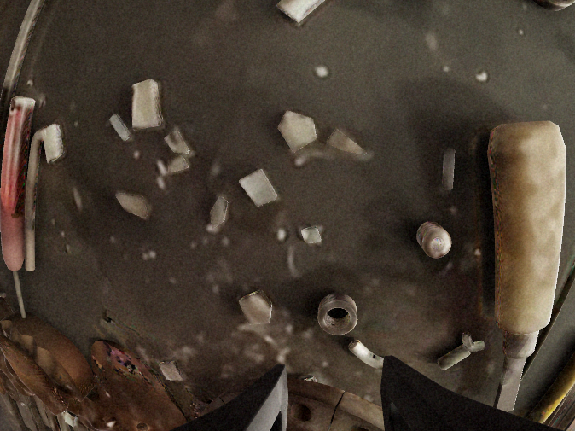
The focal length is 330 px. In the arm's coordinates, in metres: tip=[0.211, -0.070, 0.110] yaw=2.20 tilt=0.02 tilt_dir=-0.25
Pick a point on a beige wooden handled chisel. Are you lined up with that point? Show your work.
Beige wooden handled chisel: at (537, 237)
Where the gripper would land: (334, 309)
Error right in the image ≈ 0.072 m
Error up in the image ≈ 0.039 m
Image right, in the arm's axes = (cos(yaw), sin(yaw)) = (cos(2.20), sin(2.20)) = (-0.589, 0.808)
Image up, in the arm's axes = (-sin(yaw), cos(yaw)) = (-0.808, -0.589)
Move = error right * image right + error up * image up = 0.072 * (-0.589, 0.808) + 0.039 * (-0.808, -0.589) = (-0.074, 0.035) m
New position = tip + move = (0.211, -0.070) + (-0.074, 0.035) = (0.137, -0.035) m
Length of the move = sqrt((-0.074)^2 + 0.035^2) = 0.082 m
Lined up (within 0.02 m)? 0.082 >= 0.02, so no
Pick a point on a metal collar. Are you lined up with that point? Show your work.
Metal collar: at (335, 323)
Where the gripper would land: (334, 309)
Error right in the image ≈ 0.001 m
Error up in the image ≈ -0.004 m
Image right, in the arm's axes = (cos(yaw), sin(yaw)) = (cos(2.20), sin(2.20)) = (-0.589, 0.808)
Image up, in the arm's axes = (-sin(yaw), cos(yaw)) = (-0.808, -0.589)
Move = error right * image right + error up * image up = 0.001 * (-0.589, 0.808) + (-0.004) * (-0.808, -0.589) = (0.003, 0.003) m
New position = tip + move = (0.211, -0.070) + (0.003, 0.003) = (0.214, -0.067) m
Length of the move = sqrt(0.003^2 + 0.003^2) = 0.004 m
Lined up (within 0.02 m)? 0.004 < 0.02, so yes
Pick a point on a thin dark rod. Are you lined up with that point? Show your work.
Thin dark rod: at (530, 359)
Where the gripper would land: (334, 309)
Error right in the image ≈ 0.105 m
Error up in the image ≈ -0.037 m
Image right, in the arm's axes = (cos(yaw), sin(yaw)) = (cos(2.20), sin(2.20)) = (-0.589, 0.808)
Image up, in the arm's axes = (-sin(yaw), cos(yaw)) = (-0.808, -0.589)
Move = error right * image right + error up * image up = 0.105 * (-0.589, 0.808) + (-0.037) * (-0.808, -0.589) = (-0.032, 0.107) m
New position = tip + move = (0.211, -0.070) + (-0.032, 0.107) = (0.179, 0.037) m
Length of the move = sqrt((-0.032)^2 + 0.107^2) = 0.112 m
Lined up (within 0.02 m)? 0.112 >= 0.02, so no
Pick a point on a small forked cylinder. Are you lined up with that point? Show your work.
Small forked cylinder: at (450, 356)
Where the gripper would land: (334, 309)
Error right in the image ≈ 0.055 m
Error up in the image ≈ -0.025 m
Image right, in the arm's axes = (cos(yaw), sin(yaw)) = (cos(2.20), sin(2.20)) = (-0.589, 0.808)
Image up, in the arm's axes = (-sin(yaw), cos(yaw)) = (-0.808, -0.589)
Move = error right * image right + error up * image up = 0.055 * (-0.589, 0.808) + (-0.025) * (-0.808, -0.589) = (-0.012, 0.059) m
New position = tip + move = (0.211, -0.070) + (-0.012, 0.059) = (0.199, -0.011) m
Length of the move = sqrt((-0.012)^2 + 0.059^2) = 0.060 m
Lined up (within 0.02 m)? 0.060 >= 0.02, so no
